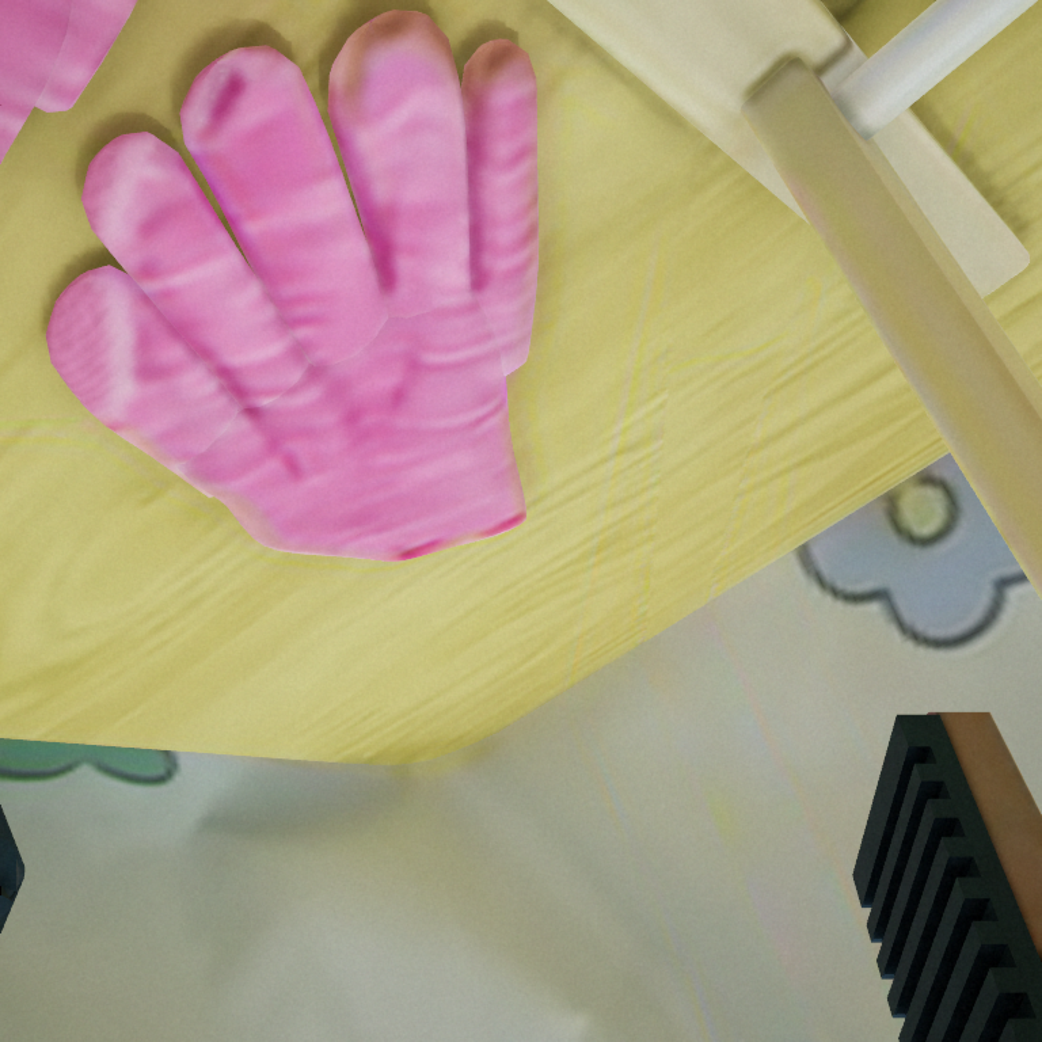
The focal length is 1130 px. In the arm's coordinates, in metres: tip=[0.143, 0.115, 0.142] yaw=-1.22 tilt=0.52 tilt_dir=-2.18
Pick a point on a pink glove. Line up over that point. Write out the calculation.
Pink glove: pixel (387, 423)
Spot straight below the gripper: (205, 1)
Offset right in the picture ≈ 0.015 m
Offset up in the picture ≈ -0.101 m
Picture right, in the arm's axes = (cos(yaw), sin(yaw)) = (cos(-1.22), sin(-1.22)) = (0.344, -0.939)
Picture up, in the arm's axes = (-sin(yaw), cos(yaw)) = (0.939, 0.344)
Move = offset right × picture right + offset up × picture up = 0.015 × (0.344, -0.939) + (-0.101) × (0.939, 0.344) = (-0.090, -0.049) m
New position = tip + move = (0.143, 0.115) + (-0.090, -0.049) = (0.053, 0.066) m
Length of the move = √((-0.090)² + (-0.049)²) = 0.102 m
Lined up to begin with (within 0.02 m)? 0.102 ≥ 0.02, so no
